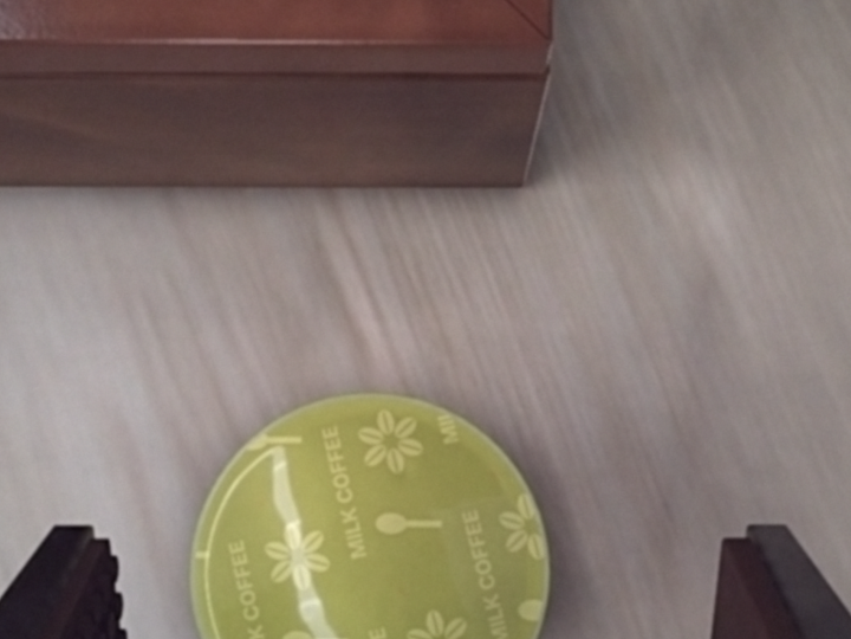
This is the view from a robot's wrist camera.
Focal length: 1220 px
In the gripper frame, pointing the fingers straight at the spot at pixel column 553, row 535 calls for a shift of 2 cm to the right and 3 cm down.
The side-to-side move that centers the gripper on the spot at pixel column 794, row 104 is 7 cm to the right.
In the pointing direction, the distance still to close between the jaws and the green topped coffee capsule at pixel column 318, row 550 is 3 cm.
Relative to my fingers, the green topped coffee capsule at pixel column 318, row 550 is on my left.
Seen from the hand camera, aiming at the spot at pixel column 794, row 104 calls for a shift up.
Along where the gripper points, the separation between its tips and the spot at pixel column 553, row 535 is 6 cm.
